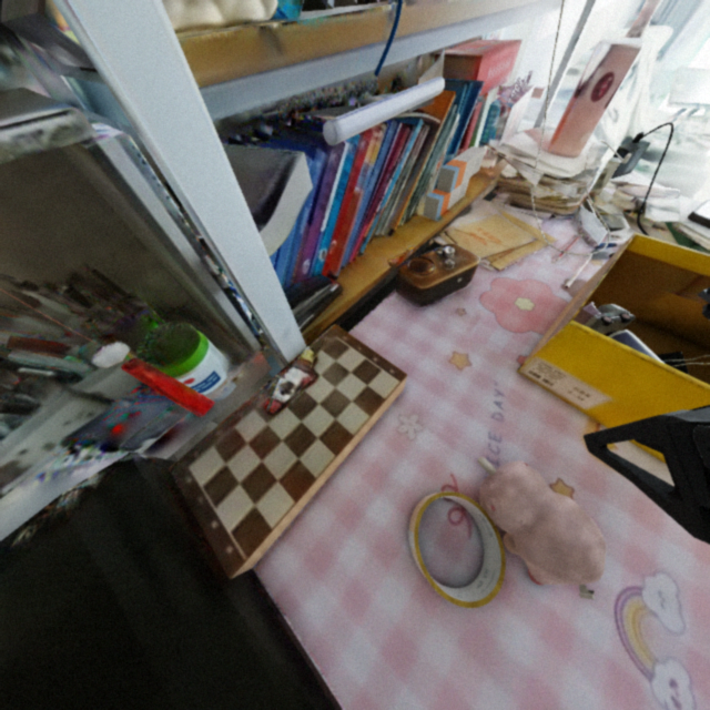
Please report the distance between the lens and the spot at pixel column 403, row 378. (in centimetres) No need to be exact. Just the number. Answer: 31
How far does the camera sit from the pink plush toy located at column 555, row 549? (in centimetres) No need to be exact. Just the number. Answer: 20
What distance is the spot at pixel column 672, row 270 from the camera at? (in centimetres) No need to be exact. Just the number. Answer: 33
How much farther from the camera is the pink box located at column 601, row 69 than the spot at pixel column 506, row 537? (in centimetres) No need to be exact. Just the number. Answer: 21
